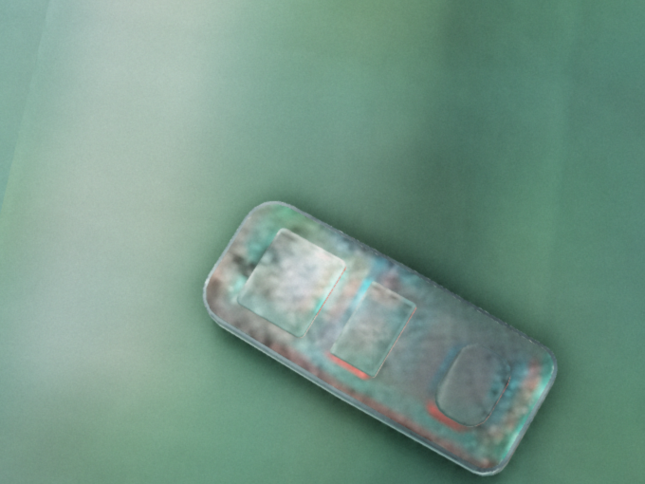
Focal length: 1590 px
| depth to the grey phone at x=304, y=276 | 526 mm |
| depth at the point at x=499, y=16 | 562 mm |
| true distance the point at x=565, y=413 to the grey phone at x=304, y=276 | 96 mm |
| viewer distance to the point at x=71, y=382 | 536 mm |
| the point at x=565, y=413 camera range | 518 mm |
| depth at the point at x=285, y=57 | 564 mm |
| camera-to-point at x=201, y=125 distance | 559 mm |
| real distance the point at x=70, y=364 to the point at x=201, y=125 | 95 mm |
